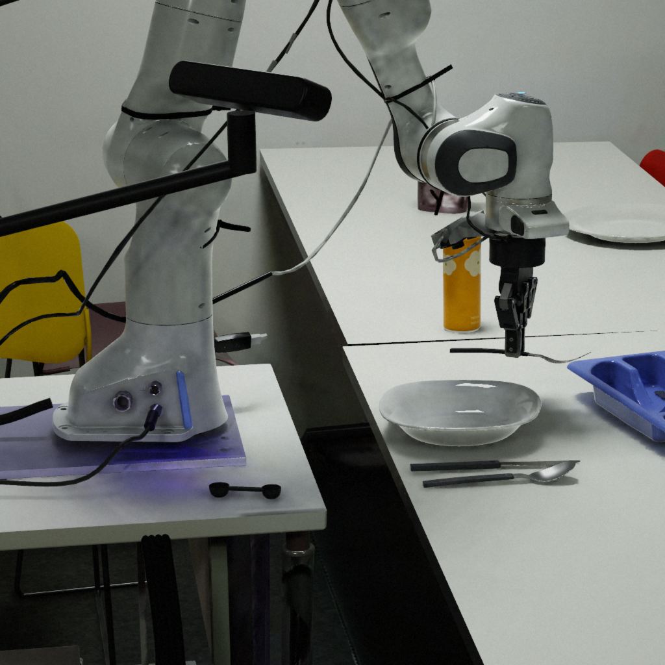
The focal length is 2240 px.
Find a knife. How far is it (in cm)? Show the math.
Pixel: (455, 465)
Opposite edges: (409, 467), (579, 461)
Span in pixels = √((579 − 409)² + (467 − 461)²) = 170 px
Actual span ≈ 21.8 cm
Depth = focal length × actual span ÷ span in pixels = 2240 × 21.8 ÷ 170 = 287.2 cm
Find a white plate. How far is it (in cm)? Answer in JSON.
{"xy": [612, 224], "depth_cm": 403.1}
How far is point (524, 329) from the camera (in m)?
3.041
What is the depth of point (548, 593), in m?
2.429
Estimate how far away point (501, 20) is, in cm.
477.7
